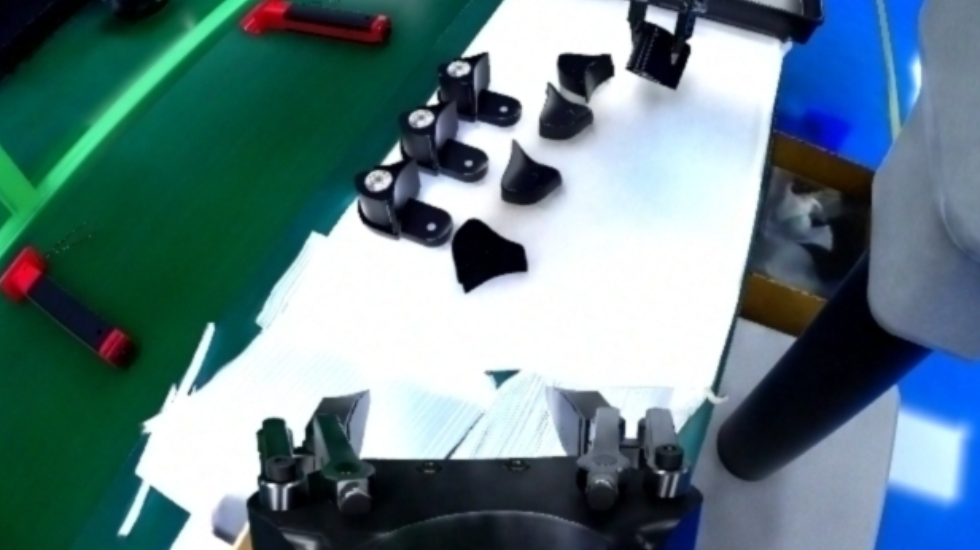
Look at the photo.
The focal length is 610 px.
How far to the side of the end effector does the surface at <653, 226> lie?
Approximately 21.2 centimetres right.
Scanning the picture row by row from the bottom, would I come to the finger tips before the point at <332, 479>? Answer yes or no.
No.
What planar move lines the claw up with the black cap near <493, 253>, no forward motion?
About 4.6 centimetres right and 3.0 centimetres up.
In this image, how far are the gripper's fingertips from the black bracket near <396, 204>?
It measures 37.8 centimetres.
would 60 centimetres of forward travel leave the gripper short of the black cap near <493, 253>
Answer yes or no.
no
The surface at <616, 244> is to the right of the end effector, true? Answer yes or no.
yes
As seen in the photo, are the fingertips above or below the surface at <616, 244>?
In the photo, the fingertips are below the surface at <616, 244>.
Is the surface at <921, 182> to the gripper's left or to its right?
Right, that's it.
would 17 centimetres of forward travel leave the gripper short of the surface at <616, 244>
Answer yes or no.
yes
